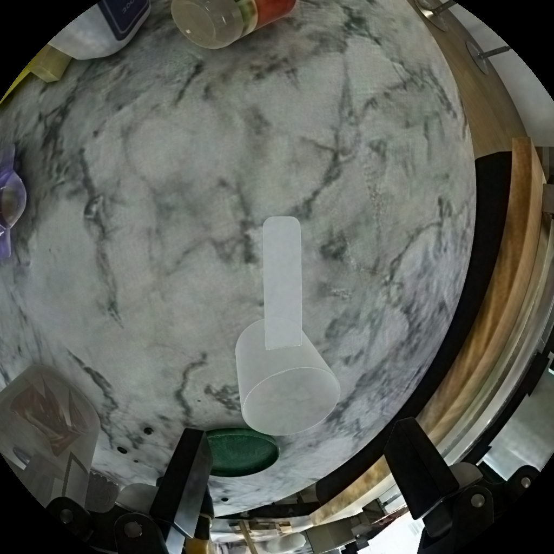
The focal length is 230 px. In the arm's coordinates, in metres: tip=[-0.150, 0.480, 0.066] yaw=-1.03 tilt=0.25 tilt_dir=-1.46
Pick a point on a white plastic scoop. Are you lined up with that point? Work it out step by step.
White plastic scoop: at (269, 382)
Going straight down, the gripper lands at: (269, 348)
Offset right in the image ~ -0.001 m
Offset up in the image ~ -0.024 m
Image right, in the arm's axes = (cos(yaw), sin(yaw)) = (cos(-1.03), sin(-1.03)) = (0.515, -0.857)
Image up, in the arm's axes = (-sin(yaw), cos(yaw)) = (0.857, 0.515)
Move = offset right * image right + offset up * image up = -0.001 * (0.515, -0.857) + (-0.024) * (0.857, 0.515) = (-0.021, -0.012) m
Target = tip + move = (-0.150, 0.480) + (-0.021, -0.012) = (-0.171, 0.468) m
Distance to move = sqrt((-0.021)**2 + (-0.012)**2) = 0.024 m
Lined up (within 0.02 m)? 0.024 >= 0.02, so no
